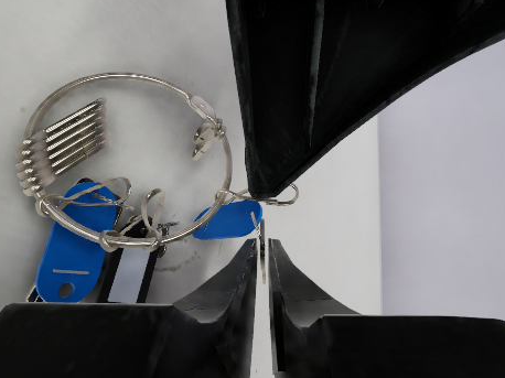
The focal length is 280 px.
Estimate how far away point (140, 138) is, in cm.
14.9
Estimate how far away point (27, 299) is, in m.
0.101
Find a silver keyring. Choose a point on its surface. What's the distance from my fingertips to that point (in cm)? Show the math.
Where the fingertips would meet: pixel (262, 235), depth ≈ 13.9 cm
Silver keyring: pixel (44, 152), depth ≈ 10.6 cm
Forward = object depth - fingertip depth = 10.6 - 13.9 = -3.3 cm
Right of the fingertips ≈ -8.3 cm
Down from the fingertips ≈ -3.8 cm
Total distance = √(forward² + right² + down²) = √((-3.3)² + (-8.3)² + (-3.8)²) = 9.7 cm
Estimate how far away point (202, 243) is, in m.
0.176
